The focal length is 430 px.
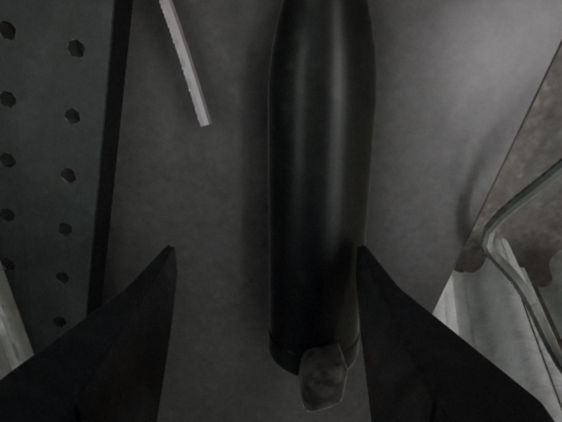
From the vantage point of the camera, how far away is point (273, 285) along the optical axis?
0.17 m

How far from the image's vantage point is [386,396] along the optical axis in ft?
0.38

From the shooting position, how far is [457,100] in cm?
17.0

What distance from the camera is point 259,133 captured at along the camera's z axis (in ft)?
0.59

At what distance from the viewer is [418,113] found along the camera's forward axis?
173 millimetres

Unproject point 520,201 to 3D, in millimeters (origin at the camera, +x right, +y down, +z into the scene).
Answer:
(88, -3, 157)

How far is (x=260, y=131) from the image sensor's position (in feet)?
0.59

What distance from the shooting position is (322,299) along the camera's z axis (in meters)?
0.16

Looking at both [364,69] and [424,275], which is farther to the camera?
[424,275]

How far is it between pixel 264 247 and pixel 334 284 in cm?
5.0

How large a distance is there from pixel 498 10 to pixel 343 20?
2.70 inches

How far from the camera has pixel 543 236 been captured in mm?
1195

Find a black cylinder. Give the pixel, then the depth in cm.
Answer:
(304, 336), 16.9 cm

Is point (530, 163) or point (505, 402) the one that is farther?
point (530, 163)

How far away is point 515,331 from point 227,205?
0.78 m

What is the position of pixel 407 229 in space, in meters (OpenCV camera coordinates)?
(0.057, 0.009, 0.192)

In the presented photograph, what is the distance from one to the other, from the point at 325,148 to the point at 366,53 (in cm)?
3.3
